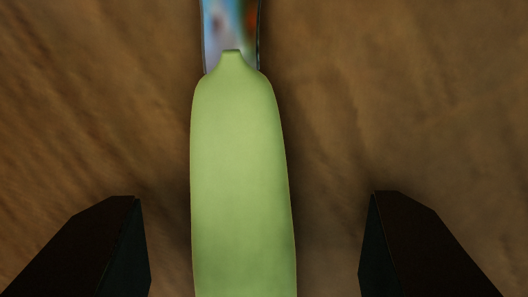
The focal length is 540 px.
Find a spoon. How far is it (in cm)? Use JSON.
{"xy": [246, 150], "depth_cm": 9.3}
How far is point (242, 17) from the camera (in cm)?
8.9
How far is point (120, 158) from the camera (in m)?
0.109
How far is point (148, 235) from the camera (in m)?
0.121
